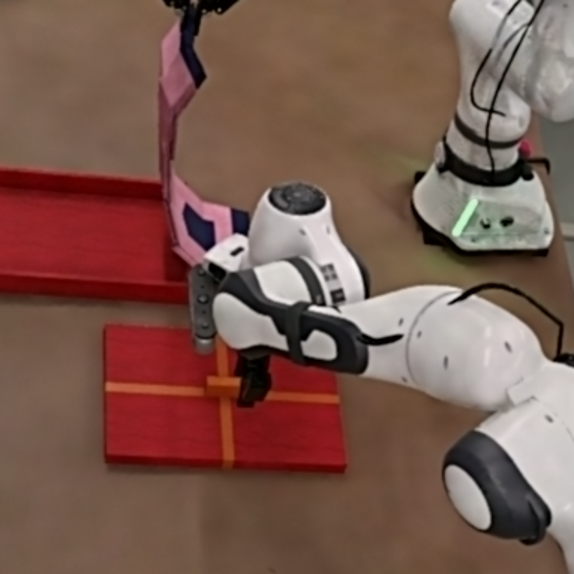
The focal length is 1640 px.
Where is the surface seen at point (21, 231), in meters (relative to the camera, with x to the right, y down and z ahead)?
(-0.381, -0.080, 2.387)

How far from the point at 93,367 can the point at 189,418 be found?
0.157 m

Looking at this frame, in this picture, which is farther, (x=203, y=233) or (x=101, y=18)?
(x=101, y=18)

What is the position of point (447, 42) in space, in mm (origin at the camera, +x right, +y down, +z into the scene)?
(284, -433, 2890)

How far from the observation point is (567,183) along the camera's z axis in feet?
12.481

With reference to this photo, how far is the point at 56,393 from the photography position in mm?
2215

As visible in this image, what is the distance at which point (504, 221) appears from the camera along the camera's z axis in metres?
2.525

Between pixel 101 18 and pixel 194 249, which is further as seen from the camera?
pixel 101 18

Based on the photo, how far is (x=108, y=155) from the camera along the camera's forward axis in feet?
8.308

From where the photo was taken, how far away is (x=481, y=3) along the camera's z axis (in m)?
2.313

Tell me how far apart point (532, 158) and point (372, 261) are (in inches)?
15.35

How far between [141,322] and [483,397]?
0.859 m

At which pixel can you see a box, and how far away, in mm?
(45, 245), 2379 mm

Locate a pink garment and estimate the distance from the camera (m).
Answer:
[213, 225], 2.449 m

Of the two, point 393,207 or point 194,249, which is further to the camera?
point 393,207

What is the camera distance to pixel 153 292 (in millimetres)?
2337

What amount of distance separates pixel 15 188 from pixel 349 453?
64.3 cm

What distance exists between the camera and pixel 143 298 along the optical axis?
2345 millimetres

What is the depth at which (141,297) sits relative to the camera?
2343 mm
